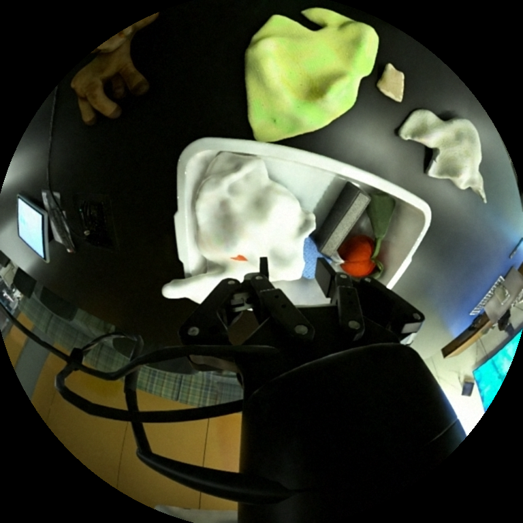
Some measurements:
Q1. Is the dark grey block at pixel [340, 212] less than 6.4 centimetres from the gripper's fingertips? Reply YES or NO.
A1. NO

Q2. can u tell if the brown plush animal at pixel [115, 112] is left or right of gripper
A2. Left

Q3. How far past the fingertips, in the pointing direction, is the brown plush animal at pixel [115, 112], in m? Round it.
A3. Approximately 0.10 metres

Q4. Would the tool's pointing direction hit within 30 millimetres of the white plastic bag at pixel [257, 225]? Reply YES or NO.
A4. NO

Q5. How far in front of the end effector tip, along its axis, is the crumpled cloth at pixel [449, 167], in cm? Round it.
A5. Approximately 8 centimetres

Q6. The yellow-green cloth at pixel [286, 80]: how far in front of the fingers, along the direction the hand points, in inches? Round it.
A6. Approximately 4 inches

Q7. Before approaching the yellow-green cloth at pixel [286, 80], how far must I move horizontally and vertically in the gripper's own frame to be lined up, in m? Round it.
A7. Right: 0.01 metres, up: 0.23 metres

